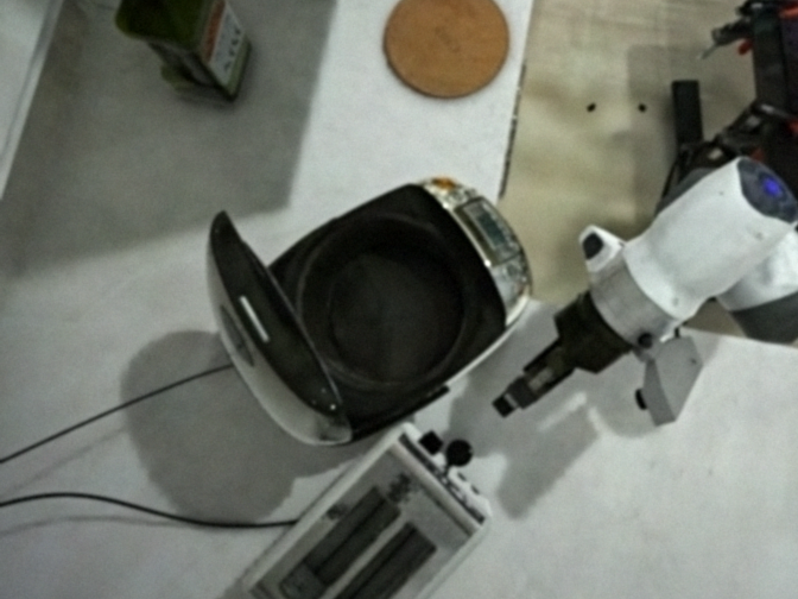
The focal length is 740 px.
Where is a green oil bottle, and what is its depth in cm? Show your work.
Position in the image: (207, 68)
Opposite edges: (160, 59), (225, 0)
Apparent span = sqrt((225 - 160)^2 + (59 - 0)^2) = 88 px
Real span ≈ 11.7 cm
Depth = focal length * real span / apparent span = 740 * 11.7 / 88 = 98.4 cm
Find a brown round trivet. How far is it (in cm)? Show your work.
Position in the image: (420, 42)
Opposite edges: (383, 39), (509, 39)
Apparent span = 509 - 383 = 126 px
Real span ≈ 18.4 cm
Depth = focal length * real span / apparent span = 740 * 18.4 / 126 = 108.1 cm
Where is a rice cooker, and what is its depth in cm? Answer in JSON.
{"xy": [242, 290], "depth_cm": 60.6}
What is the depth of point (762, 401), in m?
0.985
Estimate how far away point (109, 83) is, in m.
1.075
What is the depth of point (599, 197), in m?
2.013
